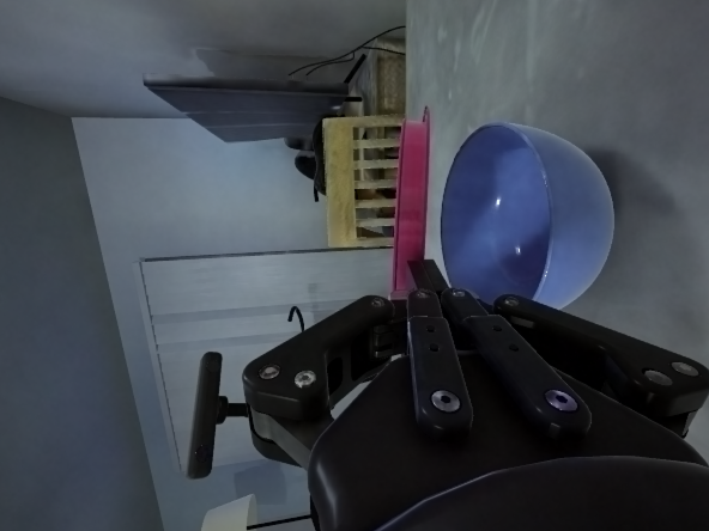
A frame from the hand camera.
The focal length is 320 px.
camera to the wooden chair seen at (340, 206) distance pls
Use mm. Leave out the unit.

1095

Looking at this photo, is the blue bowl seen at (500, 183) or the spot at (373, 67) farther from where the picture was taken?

spot at (373, 67)

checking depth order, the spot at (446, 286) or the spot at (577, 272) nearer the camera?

spot at (446, 286)

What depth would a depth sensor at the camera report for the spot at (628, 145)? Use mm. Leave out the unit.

196

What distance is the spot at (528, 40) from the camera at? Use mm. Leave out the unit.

277

